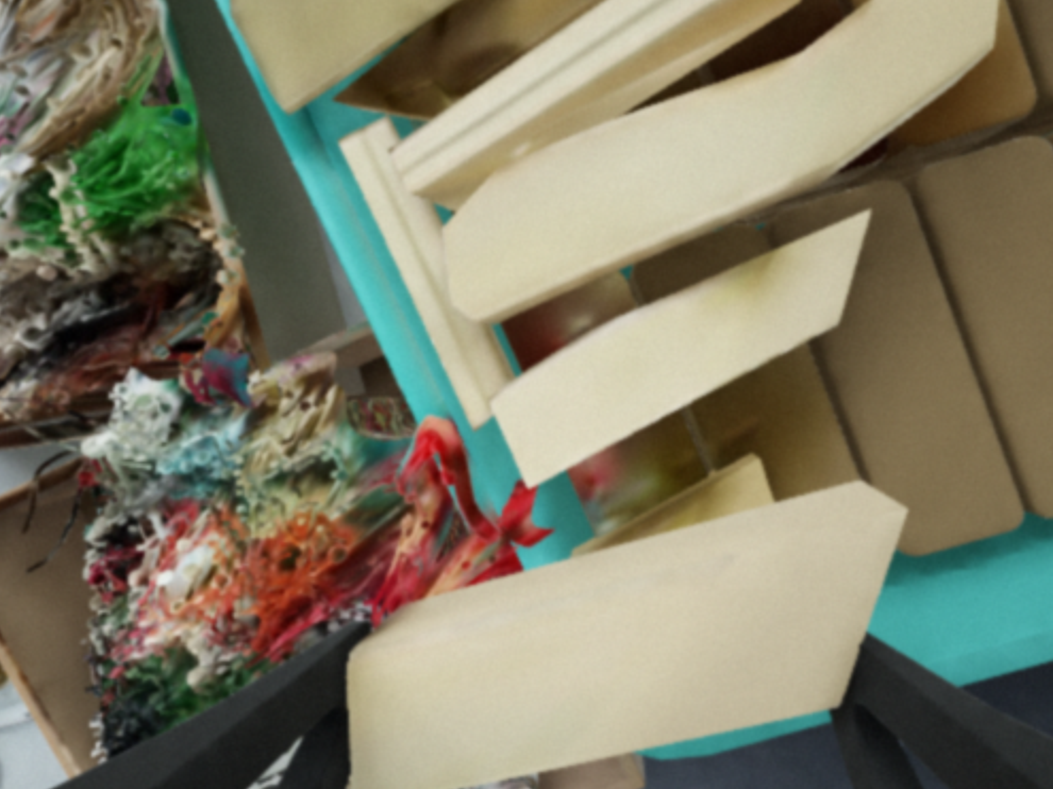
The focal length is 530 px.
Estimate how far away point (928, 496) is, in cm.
19.6
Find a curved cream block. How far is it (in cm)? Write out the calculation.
Location: (671, 147)
Edge pixels: (447, 272), (997, 19)
Size in pixels = √((997 − 447)² + (272 − 19)²) = 605 px
True size ≈ 15.0 cm
Distance from the camera = focal length × true size / size in pixels = 530 × 15.0 / 605 = 13.1 cm
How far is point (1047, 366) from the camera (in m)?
0.191
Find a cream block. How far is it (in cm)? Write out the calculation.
Location: (637, 668)
Edge pixels: (348, 727), (882, 584)
Size in pixels = √((882 − 348)² + (727 − 584)²) = 553 px
True size ≈ 9.5 cm
Distance from the camera = focal length × true size / size in pixels = 530 × 9.5 / 553 = 9.1 cm
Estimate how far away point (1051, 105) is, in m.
0.184
